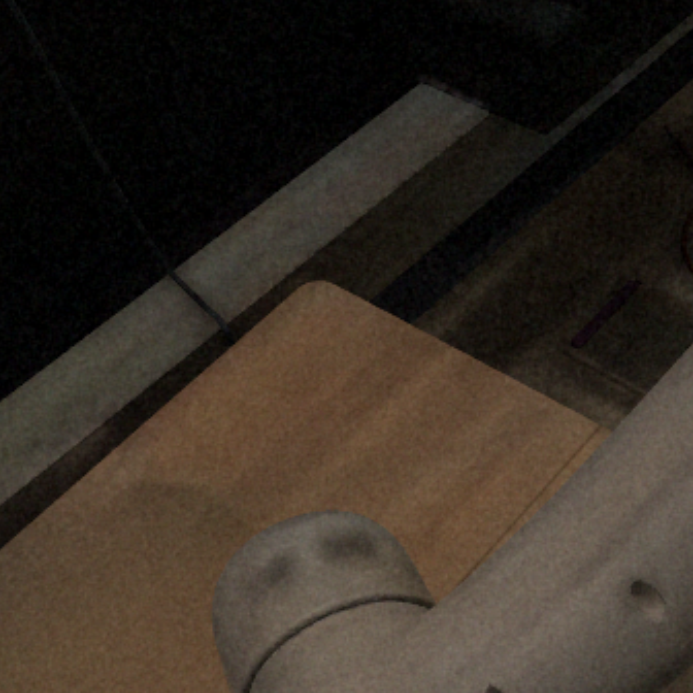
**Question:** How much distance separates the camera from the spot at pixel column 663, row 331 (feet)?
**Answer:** 5.3

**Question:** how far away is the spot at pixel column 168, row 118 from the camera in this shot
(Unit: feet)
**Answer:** 3.9

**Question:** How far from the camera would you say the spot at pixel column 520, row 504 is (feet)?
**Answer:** 3.0

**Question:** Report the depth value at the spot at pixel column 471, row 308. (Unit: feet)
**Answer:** 5.6

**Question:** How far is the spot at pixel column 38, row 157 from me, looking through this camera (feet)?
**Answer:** 3.6

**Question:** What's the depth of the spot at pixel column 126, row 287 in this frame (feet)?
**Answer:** 4.1

